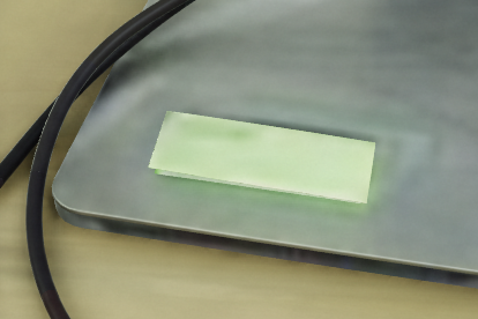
Straight-line distance, the pale green sticky note at pixel (284,168) to the dark cable at pixel (96,61)?
[A] 7.5 centimetres [B] 3.9 centimetres
=> [A]
I'm curious how long the pale green sticky note is.
[A] 6.7 centimetres [B] 39.0 centimetres [C] 21.7 centimetres [D] 12.1 centimetres
=> [A]
